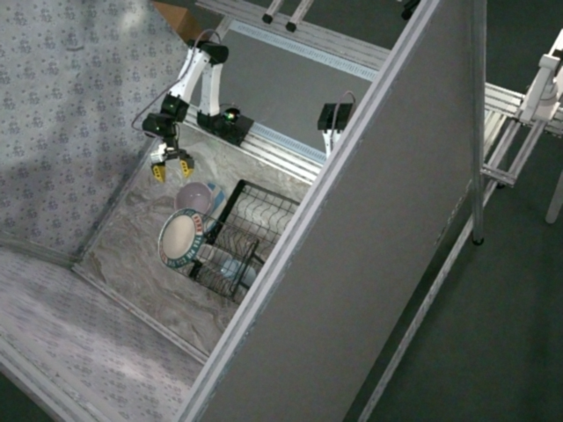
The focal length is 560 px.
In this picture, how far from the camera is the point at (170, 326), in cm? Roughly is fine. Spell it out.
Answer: Two hundred three centimetres
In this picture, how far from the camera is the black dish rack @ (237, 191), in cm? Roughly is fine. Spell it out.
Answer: Two hundred six centimetres
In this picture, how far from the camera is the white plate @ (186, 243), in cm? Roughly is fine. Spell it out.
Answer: One hundred eighty-four centimetres
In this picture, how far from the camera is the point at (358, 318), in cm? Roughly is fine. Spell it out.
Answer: One hundred forty-one centimetres
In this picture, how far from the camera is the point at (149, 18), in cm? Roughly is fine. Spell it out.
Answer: Two hundred nine centimetres
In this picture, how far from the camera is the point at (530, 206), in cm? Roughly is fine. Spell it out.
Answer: Two hundred fifty-two centimetres
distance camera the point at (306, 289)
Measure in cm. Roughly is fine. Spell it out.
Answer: Ninety-nine centimetres
